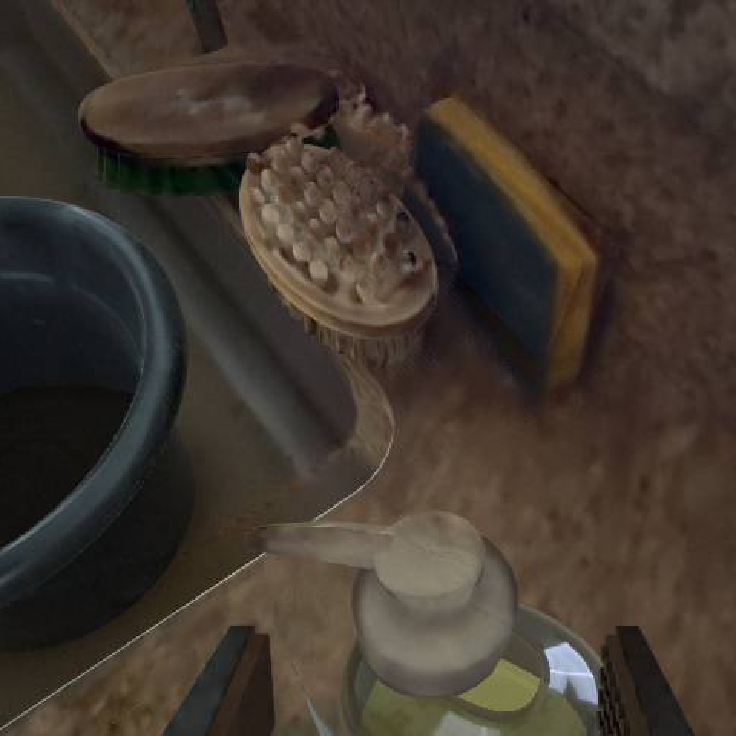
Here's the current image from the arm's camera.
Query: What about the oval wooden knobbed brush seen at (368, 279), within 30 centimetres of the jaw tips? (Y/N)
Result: Y
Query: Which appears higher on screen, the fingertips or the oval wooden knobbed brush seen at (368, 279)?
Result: the oval wooden knobbed brush seen at (368, 279)
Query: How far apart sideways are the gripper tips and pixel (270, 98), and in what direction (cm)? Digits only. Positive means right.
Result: -8.5
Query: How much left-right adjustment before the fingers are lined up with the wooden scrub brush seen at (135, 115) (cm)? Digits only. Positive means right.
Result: -14.8
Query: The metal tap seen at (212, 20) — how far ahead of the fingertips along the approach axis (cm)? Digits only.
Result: 34.3
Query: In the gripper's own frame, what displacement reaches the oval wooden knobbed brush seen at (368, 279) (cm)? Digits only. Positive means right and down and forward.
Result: (-3.0, -4.9, 16.5)
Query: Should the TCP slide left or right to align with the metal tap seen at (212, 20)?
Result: left
